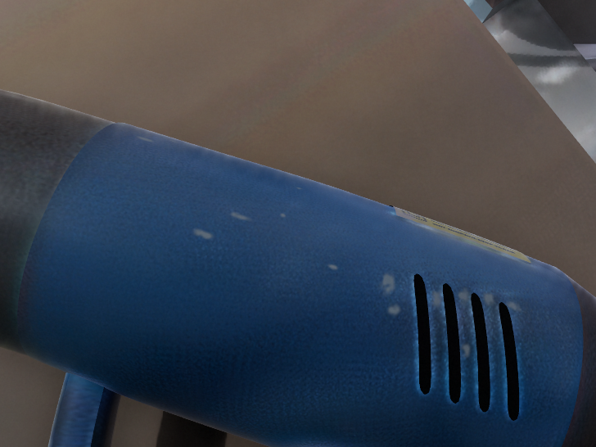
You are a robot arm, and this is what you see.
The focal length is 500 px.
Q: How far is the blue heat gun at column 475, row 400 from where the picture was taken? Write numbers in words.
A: one hundred fourteen millimetres
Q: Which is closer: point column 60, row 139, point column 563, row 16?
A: point column 60, row 139
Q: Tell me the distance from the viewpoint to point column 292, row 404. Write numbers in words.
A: one hundred sixteen millimetres
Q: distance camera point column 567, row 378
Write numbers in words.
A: one hundred sixteen millimetres
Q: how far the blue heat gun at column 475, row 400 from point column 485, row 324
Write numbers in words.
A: nineteen millimetres
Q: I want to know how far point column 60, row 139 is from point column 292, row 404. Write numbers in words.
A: eighty millimetres
